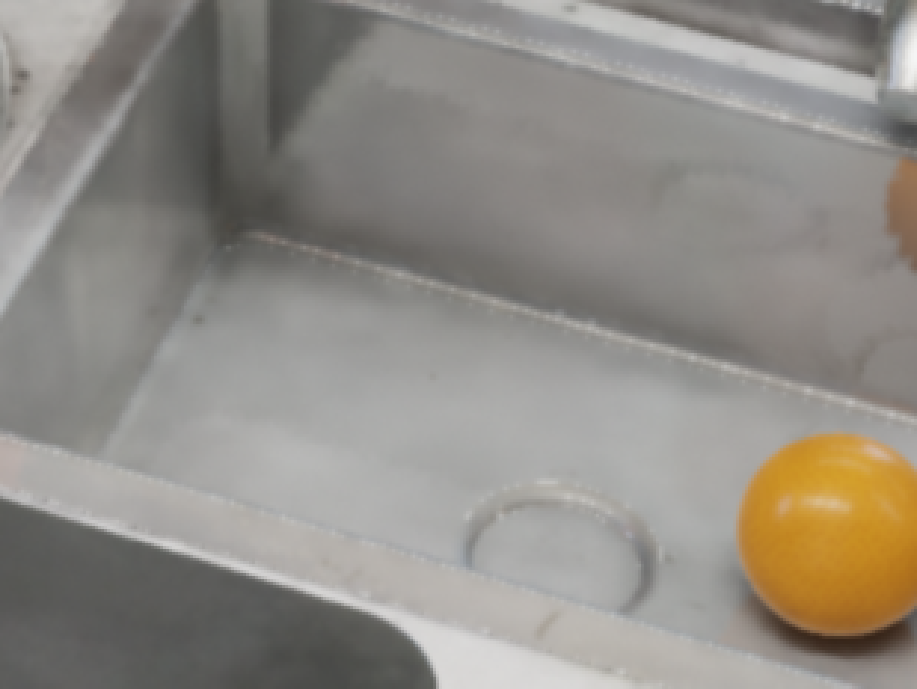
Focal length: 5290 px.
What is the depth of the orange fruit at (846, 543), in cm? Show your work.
Physical size: about 4.3 cm
Opposite edges: (765, 462), (912, 608)
Apparent size = sqrt((912 - 765)^2 + (608 - 462)^2) = 207 px
Depth = focal length * physical size / apparent size = 5290 * 4.3 / 207 = 109.9 cm
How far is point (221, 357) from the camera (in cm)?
119.1
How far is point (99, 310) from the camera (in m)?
1.154
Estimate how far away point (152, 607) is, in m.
0.843
